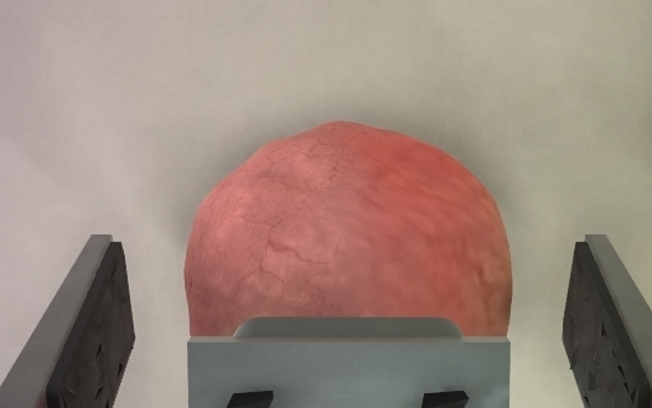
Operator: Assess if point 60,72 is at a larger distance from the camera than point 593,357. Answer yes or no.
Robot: yes
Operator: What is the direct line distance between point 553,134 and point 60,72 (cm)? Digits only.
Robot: 11.5
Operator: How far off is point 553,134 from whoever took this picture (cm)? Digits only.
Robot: 21.0
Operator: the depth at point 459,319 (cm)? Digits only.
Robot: 16.1
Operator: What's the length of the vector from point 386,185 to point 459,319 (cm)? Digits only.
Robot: 2.7
